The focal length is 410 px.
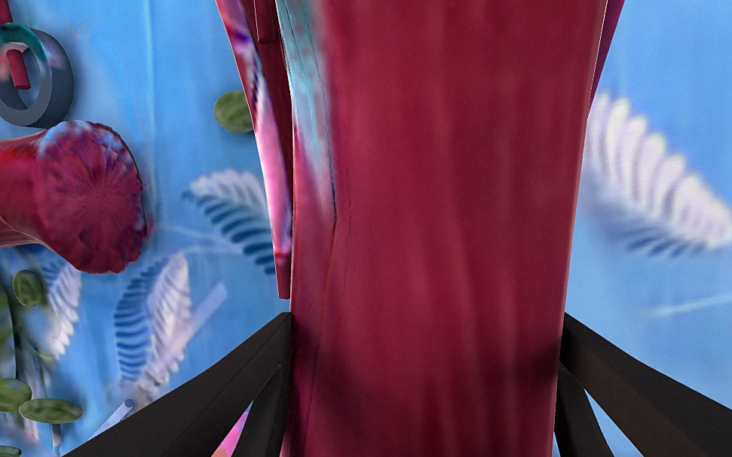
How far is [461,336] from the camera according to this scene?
8.1 cm

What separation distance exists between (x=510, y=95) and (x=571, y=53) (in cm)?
1.3

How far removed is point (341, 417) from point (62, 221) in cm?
19.4

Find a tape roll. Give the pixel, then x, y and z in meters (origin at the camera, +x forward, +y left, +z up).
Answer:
(54, 57), at (0.258, 0.178, 0.098)

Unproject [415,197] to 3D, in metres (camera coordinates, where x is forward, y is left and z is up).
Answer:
(0.083, -0.010, 0.006)

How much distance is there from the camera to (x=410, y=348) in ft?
0.277

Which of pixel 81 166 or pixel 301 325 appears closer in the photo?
pixel 301 325

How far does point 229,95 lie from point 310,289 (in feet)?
0.501

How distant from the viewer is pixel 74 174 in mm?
220

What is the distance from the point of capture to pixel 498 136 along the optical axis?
7.7cm

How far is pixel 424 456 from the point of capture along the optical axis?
0.082m

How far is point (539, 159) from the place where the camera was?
77mm

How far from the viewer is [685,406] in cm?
5.8

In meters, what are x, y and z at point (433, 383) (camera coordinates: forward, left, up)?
(0.083, -0.014, -0.033)

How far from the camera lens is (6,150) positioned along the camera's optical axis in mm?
219

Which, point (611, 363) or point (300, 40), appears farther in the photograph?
point (300, 40)

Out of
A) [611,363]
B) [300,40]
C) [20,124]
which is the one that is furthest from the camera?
[20,124]

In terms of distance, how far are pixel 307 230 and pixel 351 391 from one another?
0.140 feet
